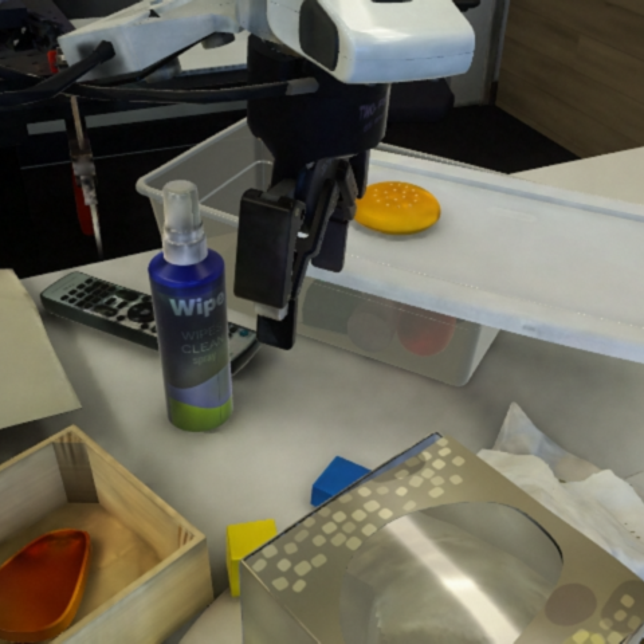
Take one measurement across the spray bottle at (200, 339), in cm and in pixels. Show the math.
Physical size ≈ 4.9 cm
Endpoints: (158, 342), (229, 338)
Size in the image = sqrt((229 - 158)^2 + (342 - 338)^2) = 71 px
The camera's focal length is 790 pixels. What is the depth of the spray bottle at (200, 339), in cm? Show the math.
Depth = focal length * physical size / size in the image = 790 * 4.9 / 71 = 54.5 cm
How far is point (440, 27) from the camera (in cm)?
33.1
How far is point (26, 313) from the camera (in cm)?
64.0
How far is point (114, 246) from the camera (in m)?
2.24
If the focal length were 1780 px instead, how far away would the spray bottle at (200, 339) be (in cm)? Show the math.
Depth = focal length * physical size / size in the image = 1780 * 4.9 / 71 = 122.8 cm
